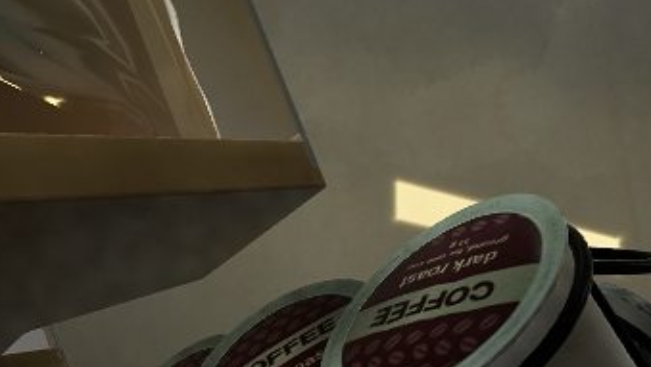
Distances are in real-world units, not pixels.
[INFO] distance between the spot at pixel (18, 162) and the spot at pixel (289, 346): 11.9 centimetres.
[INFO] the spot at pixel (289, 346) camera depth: 23.6 centimetres.
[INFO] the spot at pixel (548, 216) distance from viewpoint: 18.6 centimetres.
